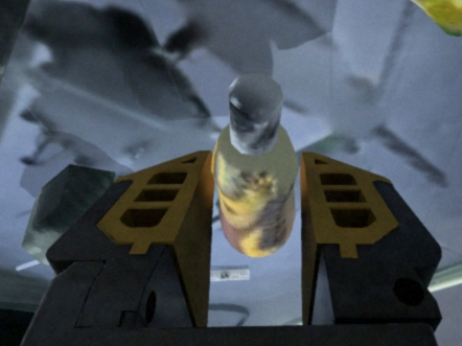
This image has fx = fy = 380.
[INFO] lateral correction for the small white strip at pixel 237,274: Left
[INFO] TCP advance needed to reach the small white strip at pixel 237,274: 3.0 inches
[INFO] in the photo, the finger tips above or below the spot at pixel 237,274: Above
